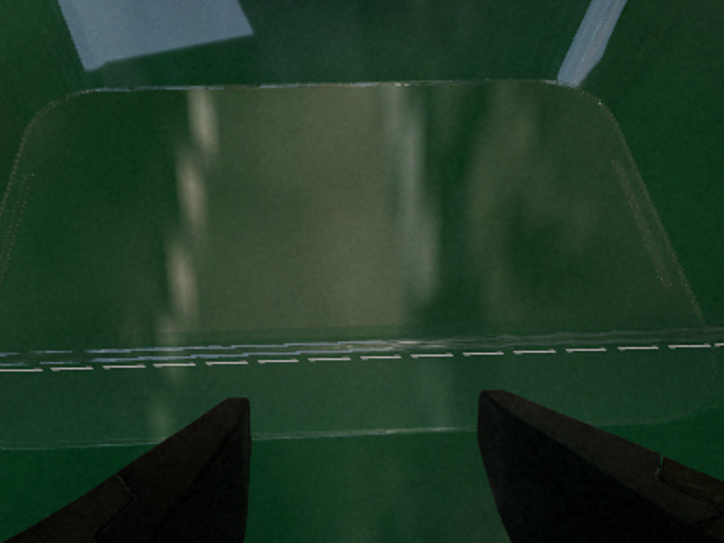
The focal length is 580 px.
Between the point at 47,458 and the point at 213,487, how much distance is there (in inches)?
4.32

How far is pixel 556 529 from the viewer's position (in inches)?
3.04

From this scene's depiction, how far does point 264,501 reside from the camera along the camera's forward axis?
0.152 meters

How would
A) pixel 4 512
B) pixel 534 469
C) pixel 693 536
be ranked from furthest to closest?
pixel 4 512 > pixel 534 469 > pixel 693 536

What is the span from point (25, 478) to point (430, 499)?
0.110 m

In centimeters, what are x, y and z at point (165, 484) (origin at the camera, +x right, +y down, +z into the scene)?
(-2.2, 2.4, 6.4)

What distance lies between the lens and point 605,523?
6.7cm

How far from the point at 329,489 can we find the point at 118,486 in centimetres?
10.0

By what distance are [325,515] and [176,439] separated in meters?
0.086

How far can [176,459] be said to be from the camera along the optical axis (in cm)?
7.1

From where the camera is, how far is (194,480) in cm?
6.5

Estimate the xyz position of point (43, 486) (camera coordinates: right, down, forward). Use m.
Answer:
(-0.086, 0.058, 0.150)

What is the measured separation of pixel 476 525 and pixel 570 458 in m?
0.091

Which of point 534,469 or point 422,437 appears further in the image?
point 422,437

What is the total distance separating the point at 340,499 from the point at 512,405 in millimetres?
78

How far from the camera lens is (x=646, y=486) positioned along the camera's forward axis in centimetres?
6.4

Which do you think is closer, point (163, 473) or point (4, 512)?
point (163, 473)

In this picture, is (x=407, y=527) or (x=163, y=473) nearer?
(x=163, y=473)

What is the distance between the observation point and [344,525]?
0.151 meters

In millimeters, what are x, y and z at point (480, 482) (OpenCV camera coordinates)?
(32, 57, 159)

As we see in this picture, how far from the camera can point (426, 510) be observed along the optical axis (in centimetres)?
15.4

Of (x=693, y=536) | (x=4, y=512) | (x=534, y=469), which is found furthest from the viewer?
(x=4, y=512)

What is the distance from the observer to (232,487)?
0.267ft
